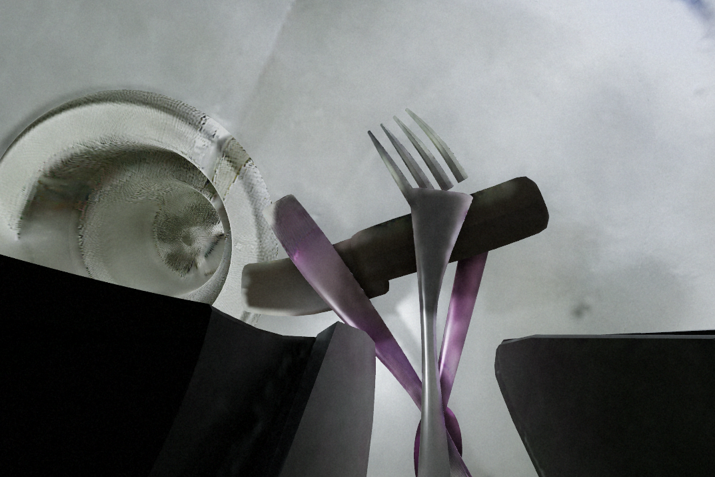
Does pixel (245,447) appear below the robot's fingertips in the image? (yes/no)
yes
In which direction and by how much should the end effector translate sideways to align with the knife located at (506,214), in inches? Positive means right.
1.0
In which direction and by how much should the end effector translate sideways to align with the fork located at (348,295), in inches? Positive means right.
-1.1
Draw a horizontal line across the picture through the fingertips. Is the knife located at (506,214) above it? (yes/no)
yes
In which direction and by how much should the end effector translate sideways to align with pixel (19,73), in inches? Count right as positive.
-6.5
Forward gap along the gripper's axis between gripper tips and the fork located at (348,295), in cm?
1.6
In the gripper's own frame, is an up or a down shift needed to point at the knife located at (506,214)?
up
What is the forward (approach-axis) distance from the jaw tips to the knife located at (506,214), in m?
0.021
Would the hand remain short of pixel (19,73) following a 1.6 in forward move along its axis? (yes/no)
yes
